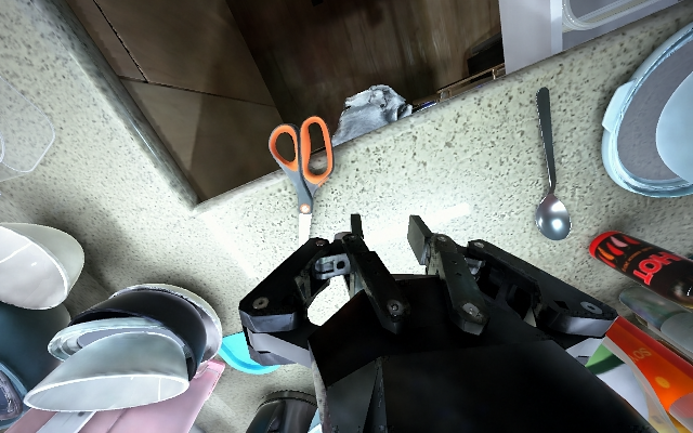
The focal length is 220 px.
the small dark sauce bottle seen at (x=677, y=281) distance to camera	0.226m
farther from viewpoint the spoon seen at (x=556, y=230) vs the pale bowl seen at (x=106, y=363)	The spoon
measured depth of the orange-handled scissors seen at (x=308, y=181)	0.267m
the pale bowl seen at (x=106, y=363) to the small dark sauce bottle seen at (x=677, y=281) dist	0.614m
